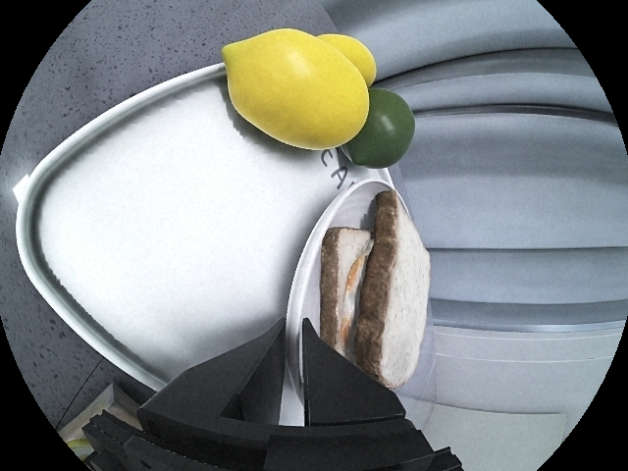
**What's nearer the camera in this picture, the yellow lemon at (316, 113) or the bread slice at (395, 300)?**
The yellow lemon.

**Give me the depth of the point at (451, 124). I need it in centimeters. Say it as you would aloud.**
Twenty-three centimetres.

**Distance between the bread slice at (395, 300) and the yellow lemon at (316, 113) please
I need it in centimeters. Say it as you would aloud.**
Twelve centimetres.

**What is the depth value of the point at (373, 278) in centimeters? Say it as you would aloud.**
Thirteen centimetres.

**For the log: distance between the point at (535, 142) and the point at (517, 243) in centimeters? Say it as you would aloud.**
Sixteen centimetres.

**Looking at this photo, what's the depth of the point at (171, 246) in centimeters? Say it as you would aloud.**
Eight centimetres.

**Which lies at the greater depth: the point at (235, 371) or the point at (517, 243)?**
The point at (517, 243).

